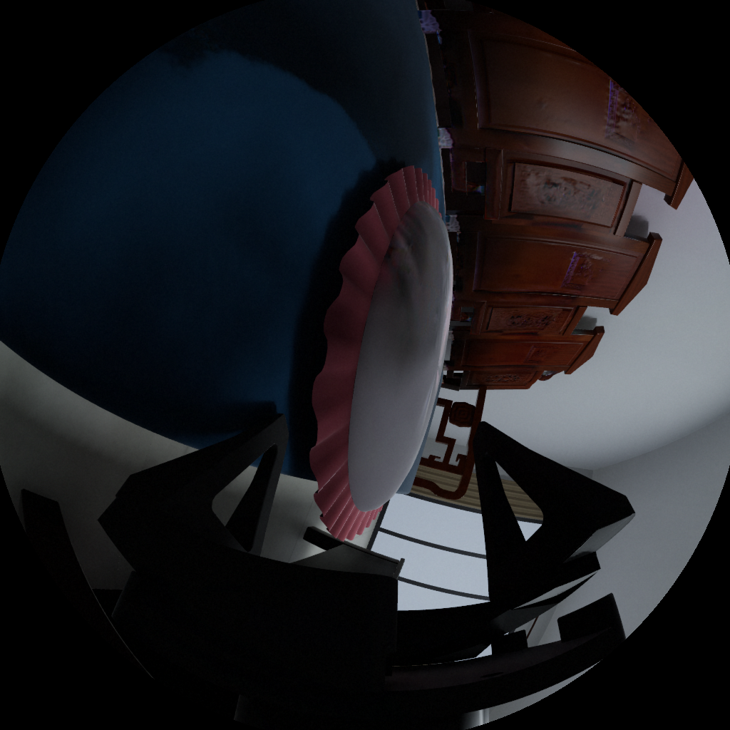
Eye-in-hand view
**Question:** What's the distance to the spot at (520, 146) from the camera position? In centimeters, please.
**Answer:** approximately 30.7 centimeters

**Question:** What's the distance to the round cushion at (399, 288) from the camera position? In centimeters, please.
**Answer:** approximately 15.3 centimeters

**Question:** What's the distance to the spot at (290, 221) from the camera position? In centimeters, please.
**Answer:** approximately 9.7 centimeters

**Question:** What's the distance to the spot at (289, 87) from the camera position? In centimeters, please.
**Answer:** approximately 6.2 centimeters

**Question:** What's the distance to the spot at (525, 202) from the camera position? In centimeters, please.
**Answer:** approximately 40.7 centimeters

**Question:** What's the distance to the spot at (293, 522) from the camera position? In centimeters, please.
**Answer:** approximately 95.7 centimeters

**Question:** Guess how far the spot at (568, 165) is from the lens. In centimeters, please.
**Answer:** approximately 29.9 centimeters

